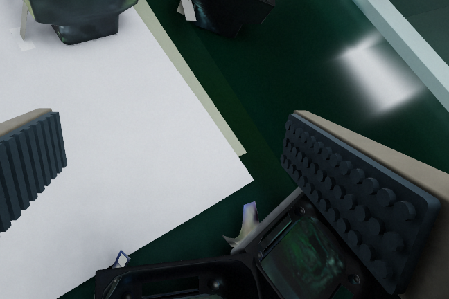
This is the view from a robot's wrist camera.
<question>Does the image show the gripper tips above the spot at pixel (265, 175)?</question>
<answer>yes</answer>
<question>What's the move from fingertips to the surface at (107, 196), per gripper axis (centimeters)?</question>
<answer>left by 5.0 cm, down by 7.1 cm, forward by 7.0 cm</answer>
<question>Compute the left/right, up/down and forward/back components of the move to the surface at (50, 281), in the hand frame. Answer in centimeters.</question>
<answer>left by 7.7 cm, down by 10.3 cm, forward by 2.5 cm</answer>
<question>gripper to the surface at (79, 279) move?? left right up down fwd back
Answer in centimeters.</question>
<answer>left by 6.1 cm, down by 10.6 cm, forward by 2.9 cm</answer>
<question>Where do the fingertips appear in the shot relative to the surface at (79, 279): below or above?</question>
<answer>above</answer>
